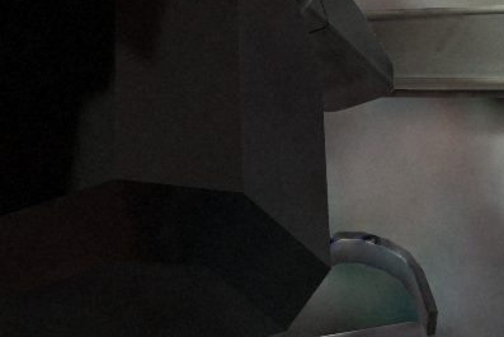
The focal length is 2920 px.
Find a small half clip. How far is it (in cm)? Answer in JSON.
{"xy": [411, 279], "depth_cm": 40.6}
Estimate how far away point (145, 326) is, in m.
0.297
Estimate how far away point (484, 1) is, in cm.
44.1
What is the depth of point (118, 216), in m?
0.284
